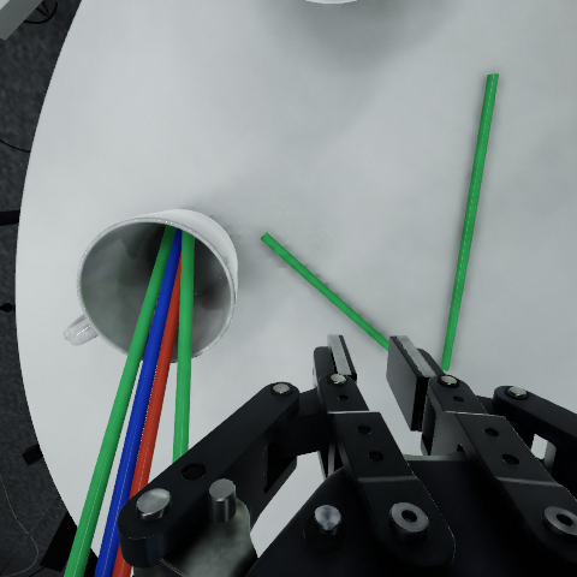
gap fingertips the red straw at <165, 355> ... 5 inches
sideways offset of the blue straw at <156, 328> from fingertips ... 5 inches to the left
wrist-cam TCP alignment to the point at <117, 13> ... 6 inches to the left, 7 inches up
